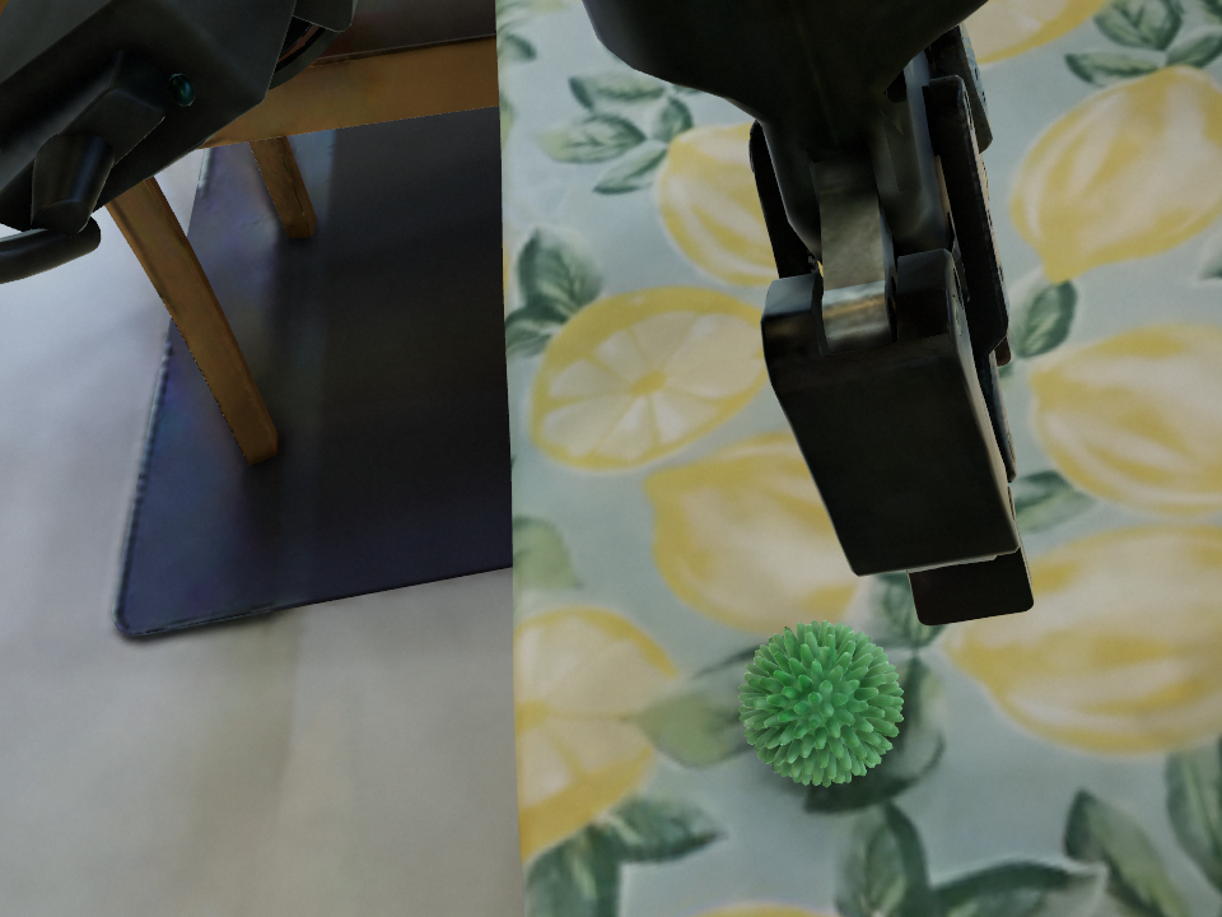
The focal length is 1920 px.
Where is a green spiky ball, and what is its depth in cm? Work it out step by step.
Position in the image: (802, 694)
Opposite edges: (743, 703), (902, 703)
Size in the image = 902 - 743 = 159 px
Actual size ≈ 3.7 cm
Depth = focal length * actual size / size in the image = 1920 * 3.7 / 159 = 44.7 cm
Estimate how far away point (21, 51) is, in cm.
23.9
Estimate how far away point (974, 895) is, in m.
0.433
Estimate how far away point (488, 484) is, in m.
1.605
